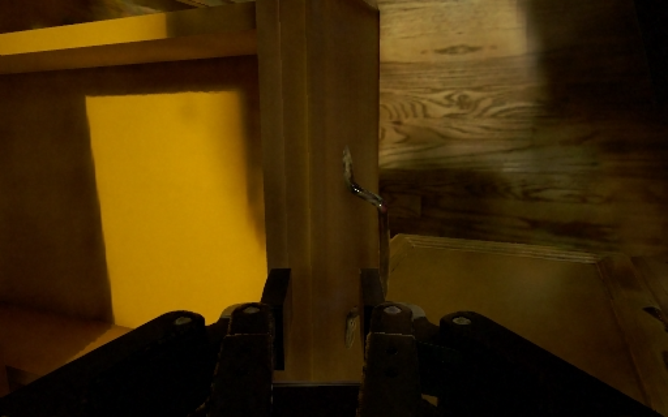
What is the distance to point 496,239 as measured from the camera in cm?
101.8

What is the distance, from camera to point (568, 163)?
93.5 centimetres

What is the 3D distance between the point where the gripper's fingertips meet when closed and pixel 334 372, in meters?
0.12

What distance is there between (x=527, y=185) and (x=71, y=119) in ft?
2.78

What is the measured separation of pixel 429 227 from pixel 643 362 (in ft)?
2.02

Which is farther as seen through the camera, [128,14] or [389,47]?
[389,47]

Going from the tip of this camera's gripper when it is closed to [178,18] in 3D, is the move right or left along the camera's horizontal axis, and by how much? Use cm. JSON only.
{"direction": "left", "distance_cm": 7.9}

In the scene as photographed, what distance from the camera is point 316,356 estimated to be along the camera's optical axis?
24.9 cm

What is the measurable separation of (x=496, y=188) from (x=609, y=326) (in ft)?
1.55

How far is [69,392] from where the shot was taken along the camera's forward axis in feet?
0.32

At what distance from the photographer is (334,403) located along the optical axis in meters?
0.10

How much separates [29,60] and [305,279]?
10.59 inches

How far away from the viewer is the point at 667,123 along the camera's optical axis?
858 mm

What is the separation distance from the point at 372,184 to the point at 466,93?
2.455 ft

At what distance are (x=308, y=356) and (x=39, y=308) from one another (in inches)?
14.78

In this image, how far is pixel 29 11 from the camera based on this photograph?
36.1 cm

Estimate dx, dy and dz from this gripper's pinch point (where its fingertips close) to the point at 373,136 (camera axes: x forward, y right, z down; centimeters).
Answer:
(13.1, 3.0, -8.1)

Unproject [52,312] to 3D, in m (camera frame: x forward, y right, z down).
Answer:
(0.473, -0.285, 0.105)

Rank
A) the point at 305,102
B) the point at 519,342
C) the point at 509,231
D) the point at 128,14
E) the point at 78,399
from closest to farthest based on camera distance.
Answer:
the point at 78,399
the point at 519,342
the point at 305,102
the point at 128,14
the point at 509,231

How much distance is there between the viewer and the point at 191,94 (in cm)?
35.6

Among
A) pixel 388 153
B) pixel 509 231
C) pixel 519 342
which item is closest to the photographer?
pixel 519 342

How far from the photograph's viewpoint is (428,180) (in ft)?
3.45

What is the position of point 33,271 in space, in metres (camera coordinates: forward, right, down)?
(0.474, -0.306, 0.064)

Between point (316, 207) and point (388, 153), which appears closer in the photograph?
point (316, 207)

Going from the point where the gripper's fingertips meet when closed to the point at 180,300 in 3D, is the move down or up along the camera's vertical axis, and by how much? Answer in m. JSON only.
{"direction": "down", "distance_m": 0.047}

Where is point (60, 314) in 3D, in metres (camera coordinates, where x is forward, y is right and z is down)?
(0.467, -0.274, 0.106)

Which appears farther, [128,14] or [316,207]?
[128,14]
